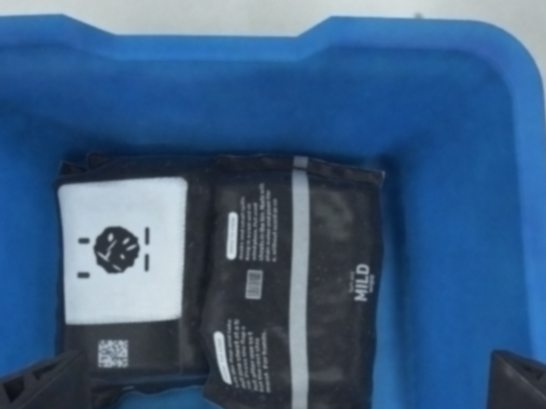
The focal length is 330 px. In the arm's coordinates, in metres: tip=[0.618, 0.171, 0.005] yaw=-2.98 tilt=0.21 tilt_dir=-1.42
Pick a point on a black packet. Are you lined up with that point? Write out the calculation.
Black packet: at (306, 312)
Where the gripper would land: (293, 312)
Error right in the picture ~ 0.005 m
Error up in the picture ~ 0.000 m
Picture right, in the arm's axes = (cos(yaw), sin(yaw)) = (cos(-2.98), sin(-2.98)) = (-0.987, -0.161)
Picture up, in the arm's axes = (-sin(yaw), cos(yaw)) = (0.161, -0.987)
Move = error right * picture right + error up * picture up = 0.005 * (-0.987, -0.161) + 0.000 * (0.161, -0.987) = (-0.005, -0.001) m
New position = tip + move = (0.618, 0.171) + (-0.005, -0.001) = (0.613, 0.170) m
Distance to move = sqrt((-0.005)**2 + (-0.001)**2) = 0.005 m
Lined up (within 0.02 m)? 0.005 < 0.02, so yes
